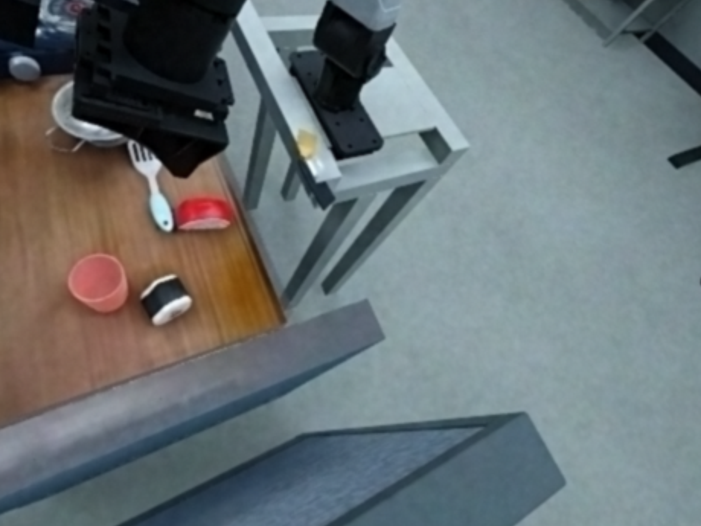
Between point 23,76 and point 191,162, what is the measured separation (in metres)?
0.30

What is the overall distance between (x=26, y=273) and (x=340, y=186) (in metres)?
0.38

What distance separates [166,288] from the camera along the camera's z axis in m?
0.35

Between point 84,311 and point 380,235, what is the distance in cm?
60.8

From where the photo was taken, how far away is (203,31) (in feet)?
0.66

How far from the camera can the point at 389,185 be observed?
0.61 m

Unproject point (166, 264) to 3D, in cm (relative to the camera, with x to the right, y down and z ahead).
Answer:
(-19.4, -0.2, 39.1)

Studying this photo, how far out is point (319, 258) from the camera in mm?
816

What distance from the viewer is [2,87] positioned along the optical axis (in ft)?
1.29

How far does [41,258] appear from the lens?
352mm

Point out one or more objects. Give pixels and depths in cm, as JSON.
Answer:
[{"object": "white slotted spatula", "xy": [160, 211], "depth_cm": 39.6}]

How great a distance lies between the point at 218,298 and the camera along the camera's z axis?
39.8 cm

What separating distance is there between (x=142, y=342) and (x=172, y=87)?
0.795 ft

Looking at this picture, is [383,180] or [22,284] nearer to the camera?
[22,284]

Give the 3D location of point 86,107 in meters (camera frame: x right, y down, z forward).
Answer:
(-0.156, -0.091, 0.200)

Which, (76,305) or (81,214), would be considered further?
(81,214)

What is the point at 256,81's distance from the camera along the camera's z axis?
56.3cm
